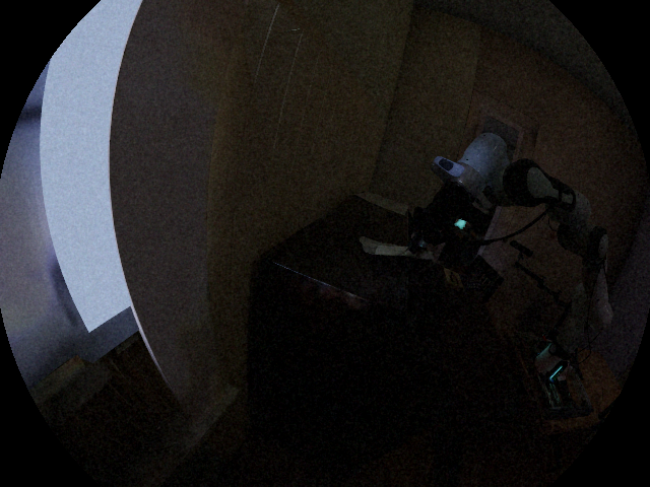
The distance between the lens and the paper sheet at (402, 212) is 1.00m.
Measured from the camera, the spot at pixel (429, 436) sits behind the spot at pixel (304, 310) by 0.53m.
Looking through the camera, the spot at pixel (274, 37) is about 0.22m away.
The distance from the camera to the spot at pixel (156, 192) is 0.17m.
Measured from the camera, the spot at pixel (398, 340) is 0.35m away.
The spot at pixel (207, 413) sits 0.37m from the camera.
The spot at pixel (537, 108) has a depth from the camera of 0.97m.
